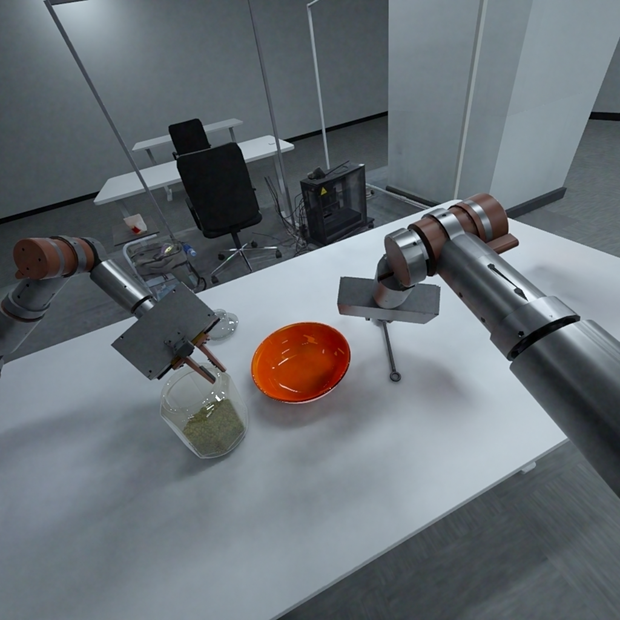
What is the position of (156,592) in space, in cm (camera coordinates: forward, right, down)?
(39.4, -20.9, 38.5)

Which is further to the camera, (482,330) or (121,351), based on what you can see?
(482,330)

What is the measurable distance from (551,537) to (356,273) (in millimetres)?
1054

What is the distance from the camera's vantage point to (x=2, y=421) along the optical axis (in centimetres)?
67.2

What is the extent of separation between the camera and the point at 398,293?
32.6 cm

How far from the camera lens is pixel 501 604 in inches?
33.06

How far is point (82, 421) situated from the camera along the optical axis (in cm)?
63.3

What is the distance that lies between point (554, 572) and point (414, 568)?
1.335 ft

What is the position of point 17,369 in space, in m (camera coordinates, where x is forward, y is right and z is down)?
(0.809, -0.820, 0.165)

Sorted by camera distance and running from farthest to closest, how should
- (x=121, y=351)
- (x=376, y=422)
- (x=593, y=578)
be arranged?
(x=593, y=578) > (x=376, y=422) > (x=121, y=351)

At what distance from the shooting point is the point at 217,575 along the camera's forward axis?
0.396 meters

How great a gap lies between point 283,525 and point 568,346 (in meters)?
0.435

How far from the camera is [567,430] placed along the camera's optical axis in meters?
0.172

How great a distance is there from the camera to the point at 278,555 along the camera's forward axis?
40.1cm

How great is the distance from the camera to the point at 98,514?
1.584 ft

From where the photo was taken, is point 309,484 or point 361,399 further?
point 361,399

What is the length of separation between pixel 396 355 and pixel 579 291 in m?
0.461
